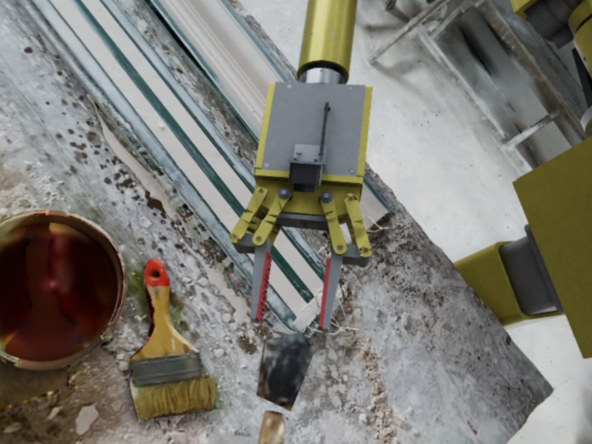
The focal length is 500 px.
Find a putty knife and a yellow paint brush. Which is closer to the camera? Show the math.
Putty knife: pixel (277, 371), depth: about 45.1 cm
Yellow paint brush: pixel (176, 367), depth: about 64.2 cm
Depths: 45.1 < 64.2
Answer: putty knife
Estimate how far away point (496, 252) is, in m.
0.883
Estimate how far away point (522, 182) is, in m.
0.820
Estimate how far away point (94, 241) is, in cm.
65.7
